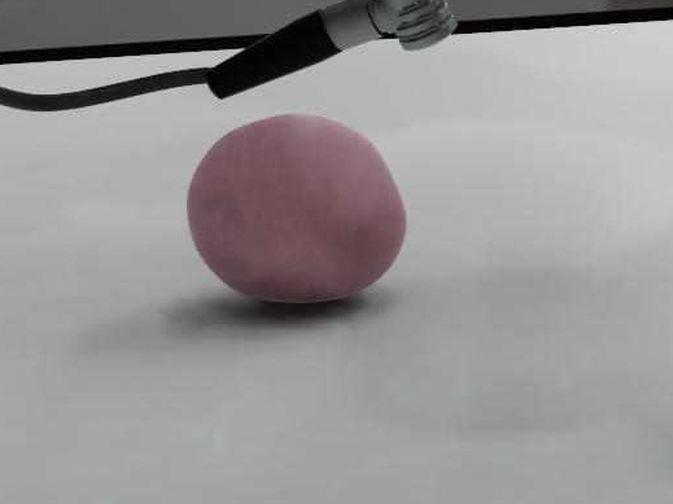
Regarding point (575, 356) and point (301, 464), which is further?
point (575, 356)

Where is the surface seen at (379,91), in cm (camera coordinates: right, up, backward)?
(1.7, 6.6, -151.8)

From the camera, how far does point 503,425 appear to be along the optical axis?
101.6 centimetres

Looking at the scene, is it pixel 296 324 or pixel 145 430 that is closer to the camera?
pixel 145 430

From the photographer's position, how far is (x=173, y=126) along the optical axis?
1.481 m

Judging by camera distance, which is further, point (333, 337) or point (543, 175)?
point (543, 175)

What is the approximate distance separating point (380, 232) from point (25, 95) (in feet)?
1.535

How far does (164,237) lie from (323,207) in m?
0.159

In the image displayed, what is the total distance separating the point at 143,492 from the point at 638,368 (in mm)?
162

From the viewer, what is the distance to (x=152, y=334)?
1.149 m

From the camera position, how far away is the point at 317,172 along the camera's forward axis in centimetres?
113.7

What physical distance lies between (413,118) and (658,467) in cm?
50.5

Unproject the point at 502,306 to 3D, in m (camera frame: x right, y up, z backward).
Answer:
(0.051, -0.017, -1.148)

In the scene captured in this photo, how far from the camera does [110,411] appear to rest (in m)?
1.065

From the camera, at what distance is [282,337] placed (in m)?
1.132

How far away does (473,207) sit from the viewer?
128.8 centimetres

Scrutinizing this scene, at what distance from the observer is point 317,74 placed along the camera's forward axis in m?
1.568

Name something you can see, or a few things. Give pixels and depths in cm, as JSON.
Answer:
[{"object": "pink peach", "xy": [305, 183], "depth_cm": 113.5}]
